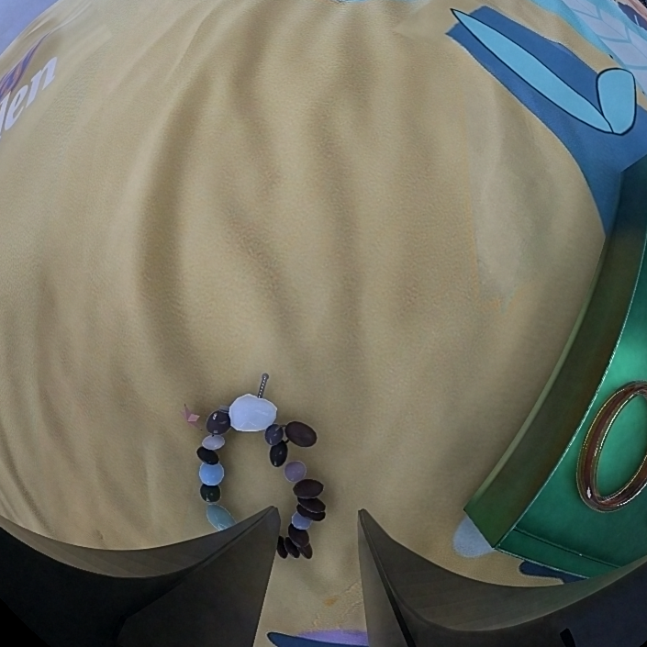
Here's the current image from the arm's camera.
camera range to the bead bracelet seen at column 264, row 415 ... 10.7 centimetres
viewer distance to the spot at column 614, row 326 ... 9.5 centimetres
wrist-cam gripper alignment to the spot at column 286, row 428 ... Left 1.2 centimetres, up 2.8 centimetres
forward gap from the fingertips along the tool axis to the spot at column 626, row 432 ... 1.6 centimetres
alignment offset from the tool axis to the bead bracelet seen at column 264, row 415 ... Left 1.9 centimetres, up 3.5 centimetres
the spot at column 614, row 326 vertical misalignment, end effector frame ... Up 6.8 centimetres
